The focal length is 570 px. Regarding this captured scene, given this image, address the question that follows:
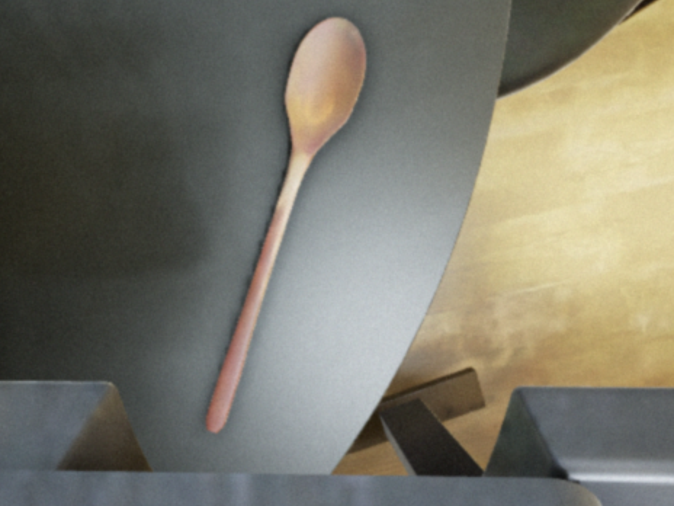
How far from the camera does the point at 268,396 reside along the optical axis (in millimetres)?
330

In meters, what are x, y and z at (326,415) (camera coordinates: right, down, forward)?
(-0.007, 0.098, 0.335)

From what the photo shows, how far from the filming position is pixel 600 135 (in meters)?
1.152

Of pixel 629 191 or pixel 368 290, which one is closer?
pixel 368 290

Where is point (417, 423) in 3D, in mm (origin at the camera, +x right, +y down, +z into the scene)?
(134, 284, 932)

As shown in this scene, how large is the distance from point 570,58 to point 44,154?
0.565m

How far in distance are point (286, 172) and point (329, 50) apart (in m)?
0.069

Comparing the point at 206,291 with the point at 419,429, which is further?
the point at 419,429

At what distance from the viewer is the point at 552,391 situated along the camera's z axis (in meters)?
0.049

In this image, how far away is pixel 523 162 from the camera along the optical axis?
1.136 meters

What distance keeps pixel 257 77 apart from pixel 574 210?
0.984 meters

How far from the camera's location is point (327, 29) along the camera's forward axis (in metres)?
0.313

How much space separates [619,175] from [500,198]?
0.249m

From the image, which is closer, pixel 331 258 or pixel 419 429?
pixel 331 258

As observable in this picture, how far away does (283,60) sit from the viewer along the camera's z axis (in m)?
0.320

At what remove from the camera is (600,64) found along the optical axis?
1.142 meters

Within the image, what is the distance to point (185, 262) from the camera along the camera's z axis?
32.0 centimetres
